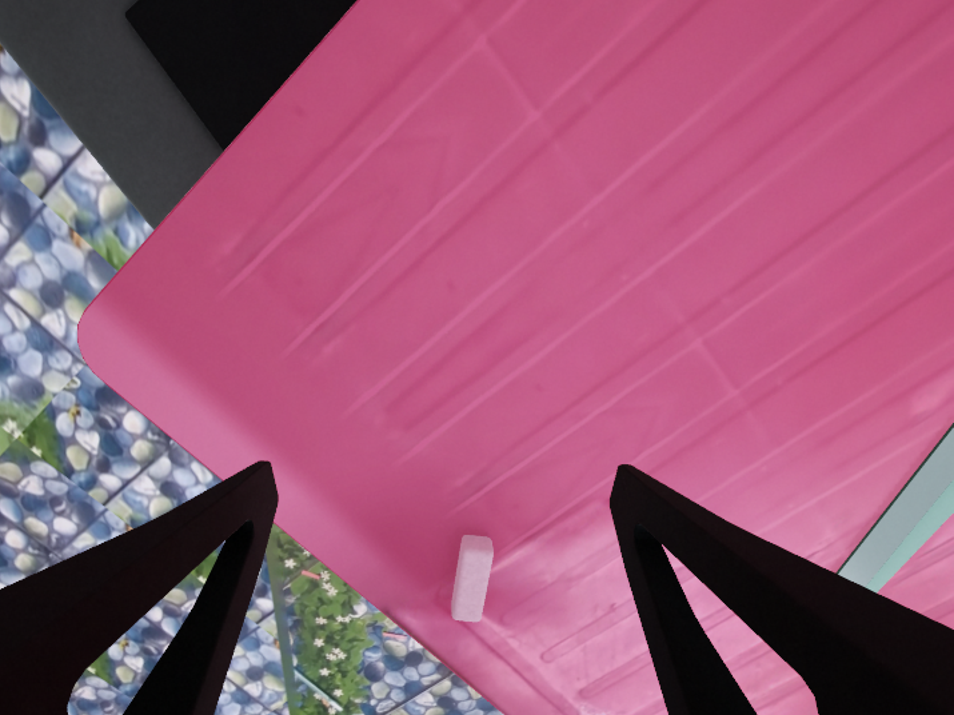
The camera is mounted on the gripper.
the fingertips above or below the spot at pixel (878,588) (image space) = above
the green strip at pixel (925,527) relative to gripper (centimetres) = right by 26.0, then down by 10.7, then forward by 8.2
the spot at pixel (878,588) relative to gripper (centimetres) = right by 24.8, then down by 14.8, then forward by 7.5
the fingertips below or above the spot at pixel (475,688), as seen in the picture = above
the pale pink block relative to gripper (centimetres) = right by 1.2, then down by 13.4, then forward by 6.5
